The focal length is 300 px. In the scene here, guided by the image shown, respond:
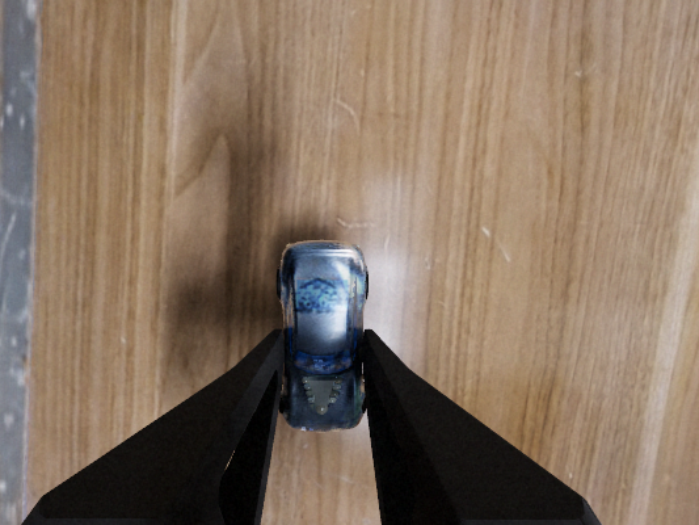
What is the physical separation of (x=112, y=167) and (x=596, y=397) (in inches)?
11.33

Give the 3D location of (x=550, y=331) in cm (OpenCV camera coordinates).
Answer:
(10.9, 3.8, 17.2)

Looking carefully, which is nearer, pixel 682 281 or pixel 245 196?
pixel 245 196

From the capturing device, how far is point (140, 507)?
0.121ft

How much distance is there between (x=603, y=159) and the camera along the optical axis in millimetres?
168

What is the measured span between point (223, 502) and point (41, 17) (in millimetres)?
226

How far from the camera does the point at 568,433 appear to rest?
17.7 cm

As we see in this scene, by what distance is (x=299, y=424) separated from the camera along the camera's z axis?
11.3cm

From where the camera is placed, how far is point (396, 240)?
160 millimetres

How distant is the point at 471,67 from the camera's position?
158mm

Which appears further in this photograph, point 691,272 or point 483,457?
point 691,272

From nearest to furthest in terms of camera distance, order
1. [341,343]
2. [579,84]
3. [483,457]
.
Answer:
[483,457] < [341,343] < [579,84]

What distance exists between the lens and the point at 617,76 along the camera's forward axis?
16.6 cm

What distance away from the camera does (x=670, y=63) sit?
16.9cm

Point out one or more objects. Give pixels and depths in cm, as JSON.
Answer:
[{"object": "blue grey toy car", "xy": [310, 398], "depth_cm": 11.0}]

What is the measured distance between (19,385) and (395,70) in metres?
0.256

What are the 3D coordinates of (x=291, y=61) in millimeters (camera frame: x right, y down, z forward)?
(-30, -102, 149)
